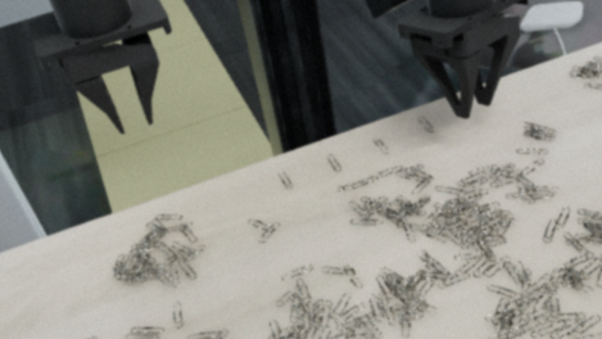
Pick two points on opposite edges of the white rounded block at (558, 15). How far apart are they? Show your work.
Actual size ≈ 9.6 cm
Edge pixels: (523, 19), (582, 13)
Apparent size = sqrt((582 - 523)^2 + (19 - 13)^2) = 59 px
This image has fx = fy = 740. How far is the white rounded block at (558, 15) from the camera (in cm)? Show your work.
Distance from the camera = focal length * actual size / apparent size = 740 * 9.6 / 59 = 120.4 cm
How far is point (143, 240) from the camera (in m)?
0.68
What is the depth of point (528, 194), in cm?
65.2
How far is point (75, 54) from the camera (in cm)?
55.6
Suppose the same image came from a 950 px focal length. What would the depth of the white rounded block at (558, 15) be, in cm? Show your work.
Distance from the camera = focal length * actual size / apparent size = 950 * 9.6 / 59 = 154.6 cm
